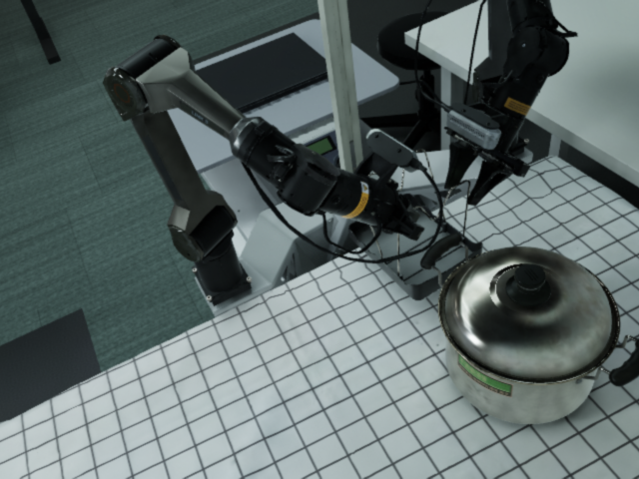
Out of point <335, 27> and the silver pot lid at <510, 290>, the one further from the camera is point <335, 27>.
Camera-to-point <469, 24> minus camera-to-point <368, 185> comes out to 84cm.
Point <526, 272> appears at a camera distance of 77cm.
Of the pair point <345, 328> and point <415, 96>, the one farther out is point <415, 96>.
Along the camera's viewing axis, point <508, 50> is 87cm out.
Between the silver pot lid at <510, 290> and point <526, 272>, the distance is 3cm.
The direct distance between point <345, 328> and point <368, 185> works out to 30cm.
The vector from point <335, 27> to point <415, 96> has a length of 182cm.
